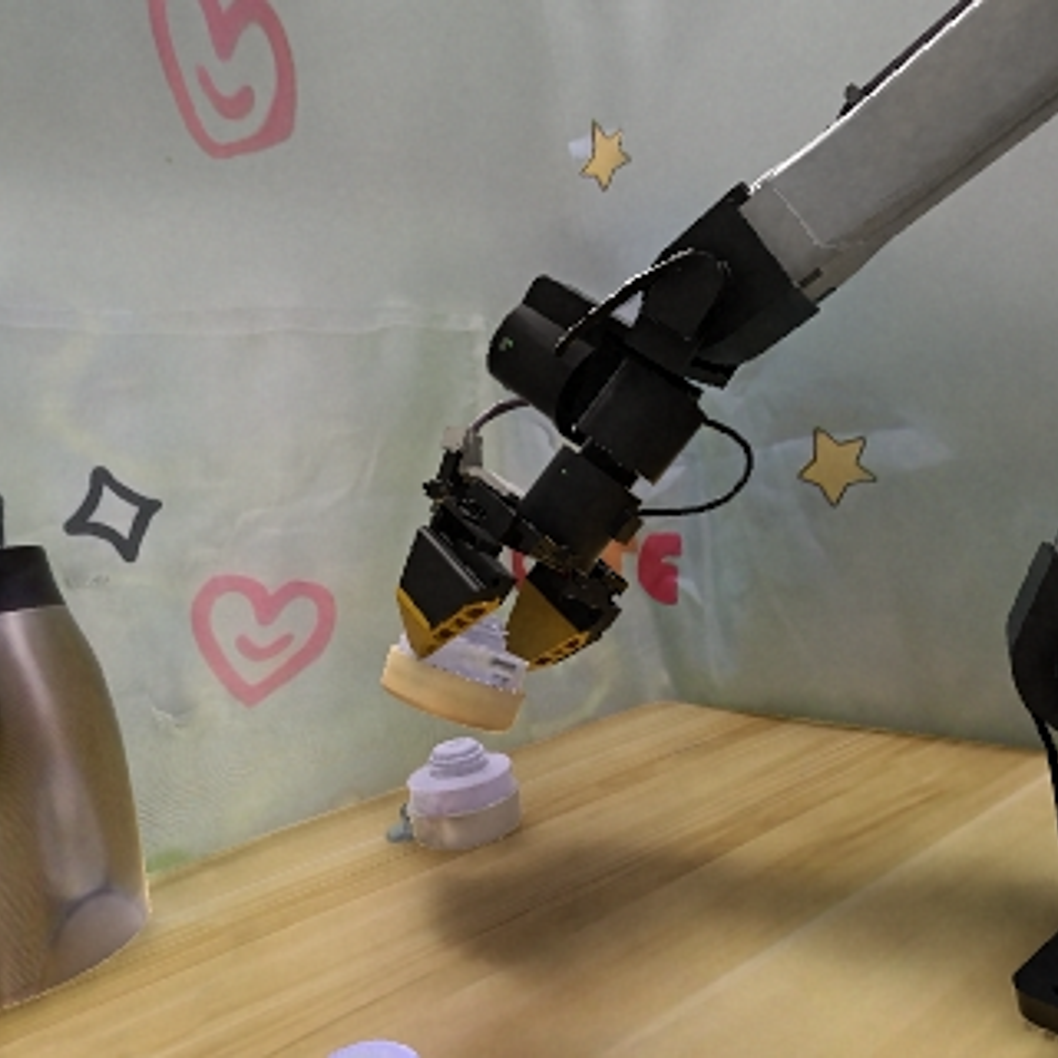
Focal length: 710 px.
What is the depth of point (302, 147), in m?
0.66
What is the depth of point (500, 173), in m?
0.76
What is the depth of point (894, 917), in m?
0.34
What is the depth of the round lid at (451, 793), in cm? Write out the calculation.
Real span ≈ 8.2 cm
Opposite edges: (409, 793), (521, 793)
Span in pixels = 521 - 409 = 112 px
Depth = focal length * real span / span in pixels = 710 * 8.2 / 112 = 52.0 cm
